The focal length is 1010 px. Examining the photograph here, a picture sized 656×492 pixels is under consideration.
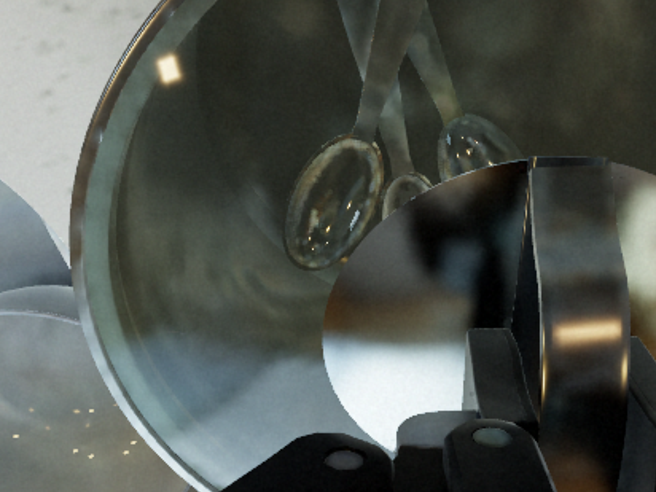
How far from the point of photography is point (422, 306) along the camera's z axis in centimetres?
16.9

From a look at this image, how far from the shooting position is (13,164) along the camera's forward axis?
0.31 metres

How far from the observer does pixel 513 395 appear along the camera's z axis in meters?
0.14

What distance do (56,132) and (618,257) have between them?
0.20 meters

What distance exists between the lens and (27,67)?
0.965 ft

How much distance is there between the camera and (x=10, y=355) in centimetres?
62.5

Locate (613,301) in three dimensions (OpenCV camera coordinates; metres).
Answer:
(0.041, 0.008, 0.142)

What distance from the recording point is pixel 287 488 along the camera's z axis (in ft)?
0.37

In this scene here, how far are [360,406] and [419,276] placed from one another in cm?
3.4

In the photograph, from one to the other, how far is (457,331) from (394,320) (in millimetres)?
11

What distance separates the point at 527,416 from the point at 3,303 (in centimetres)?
43.7

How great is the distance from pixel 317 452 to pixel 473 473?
1.9 centimetres

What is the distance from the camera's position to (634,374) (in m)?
0.15

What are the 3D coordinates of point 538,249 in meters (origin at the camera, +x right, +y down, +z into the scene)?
(0.031, 0.000, 0.148)

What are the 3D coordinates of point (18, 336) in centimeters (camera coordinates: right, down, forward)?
(-18.8, 5.5, 61.9)

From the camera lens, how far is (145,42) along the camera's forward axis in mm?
163

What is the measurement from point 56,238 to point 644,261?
24.6cm

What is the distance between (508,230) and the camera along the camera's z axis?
0.16m
